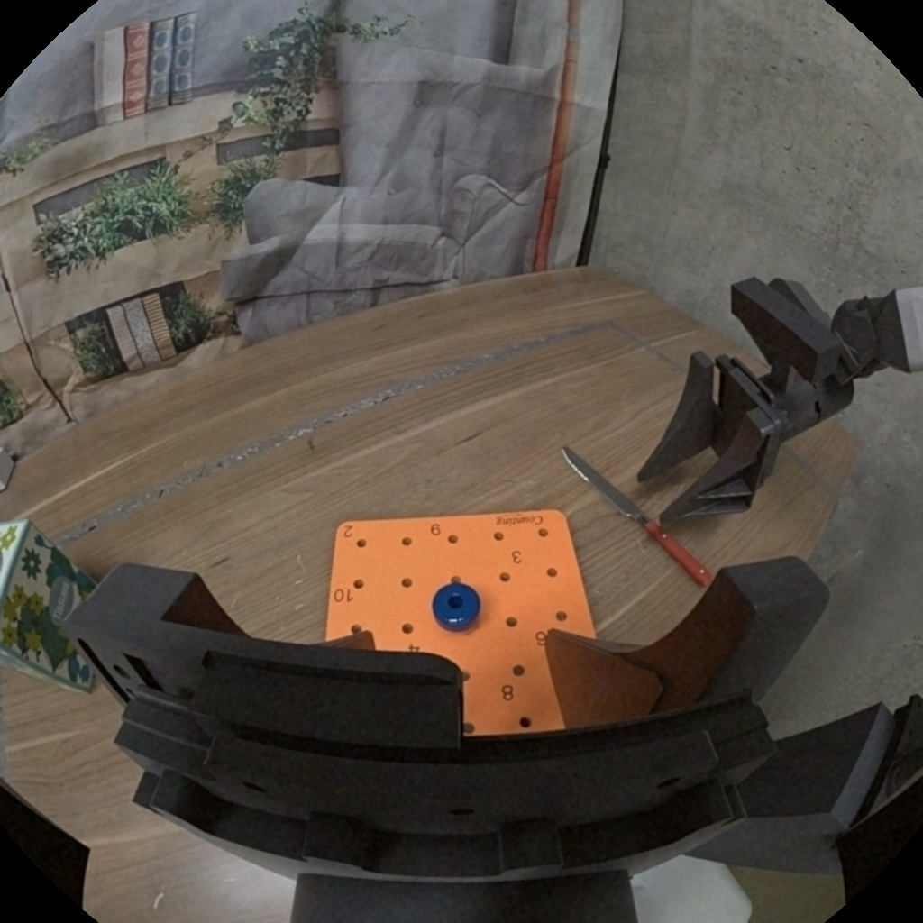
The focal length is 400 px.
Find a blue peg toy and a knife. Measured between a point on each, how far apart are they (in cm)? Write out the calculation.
Blue peg toy: at (452, 603), depth ≈ 27.1 cm
Knife: at (689, 562), depth ≈ 32.1 cm
Difference in the image plane ≈ 21.5 cm
Depth difference = 32.1 − 27.1 = 5.0 cm
Total distance = √(difference in the image plane² + depth difference²) = √(21.5² + 5.0²) = 22.1 cm
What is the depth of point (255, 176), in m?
0.406
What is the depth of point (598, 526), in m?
0.365
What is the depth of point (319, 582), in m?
0.321
